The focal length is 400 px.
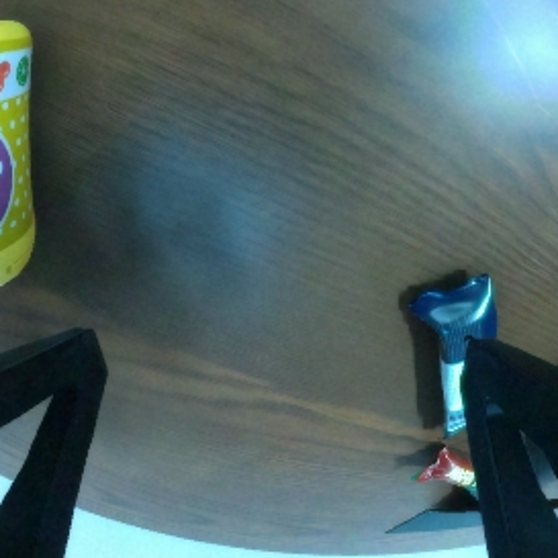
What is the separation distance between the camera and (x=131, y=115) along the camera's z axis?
5.14 inches

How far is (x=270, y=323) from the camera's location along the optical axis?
0.192m

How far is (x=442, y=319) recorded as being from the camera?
171mm

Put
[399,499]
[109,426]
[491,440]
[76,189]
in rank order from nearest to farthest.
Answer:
[491,440] → [76,189] → [109,426] → [399,499]

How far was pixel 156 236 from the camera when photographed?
0.530 ft

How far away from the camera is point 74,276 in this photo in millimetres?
175

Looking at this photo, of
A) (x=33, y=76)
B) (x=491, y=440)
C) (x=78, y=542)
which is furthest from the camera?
(x=78, y=542)

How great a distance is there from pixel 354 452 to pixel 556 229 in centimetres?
20.7

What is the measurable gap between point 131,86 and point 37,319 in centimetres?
14.1

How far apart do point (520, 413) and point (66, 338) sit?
8.3 cm

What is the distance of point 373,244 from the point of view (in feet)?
0.542

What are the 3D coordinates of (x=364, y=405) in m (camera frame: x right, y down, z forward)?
(0.052, 0.081, 0.237)

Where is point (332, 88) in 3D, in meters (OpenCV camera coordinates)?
(0.018, -0.066, 0.126)

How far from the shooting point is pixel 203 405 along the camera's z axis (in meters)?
0.233

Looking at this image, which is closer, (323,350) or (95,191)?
(95,191)

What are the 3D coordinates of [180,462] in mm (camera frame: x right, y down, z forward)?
(-77, 145, 281)

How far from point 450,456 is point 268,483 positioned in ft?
0.483

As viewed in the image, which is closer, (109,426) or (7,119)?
(7,119)

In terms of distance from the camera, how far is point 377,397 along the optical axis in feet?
0.761

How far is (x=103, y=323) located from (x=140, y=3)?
0.496 feet

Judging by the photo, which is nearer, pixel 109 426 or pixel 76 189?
pixel 76 189

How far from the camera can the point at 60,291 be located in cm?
18.0

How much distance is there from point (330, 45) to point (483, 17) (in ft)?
0.198
